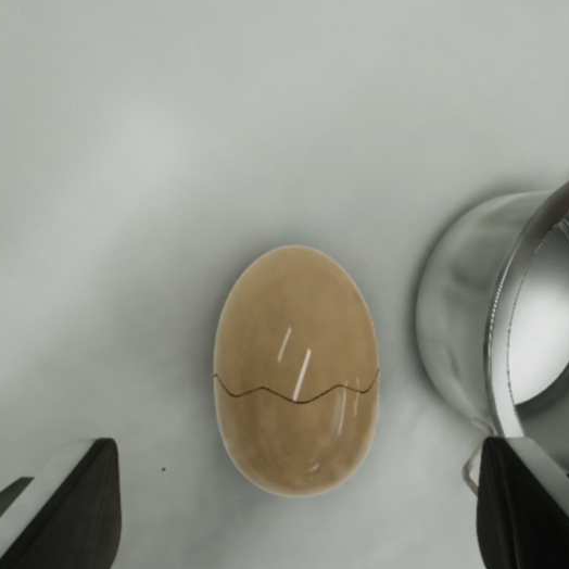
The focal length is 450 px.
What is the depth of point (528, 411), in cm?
17.1
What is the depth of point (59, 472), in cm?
6.1
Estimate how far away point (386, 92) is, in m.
0.148
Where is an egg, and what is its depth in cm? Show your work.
Position in the image: (316, 304)
Edges: (218, 324), (373, 324)
Span in the image = 373 - 218 = 155 px
Physical span ≈ 3.9 cm
Distance from the camera = focal length × physical span / span in the image = 450 × 3.9 / 155 = 11.3 cm
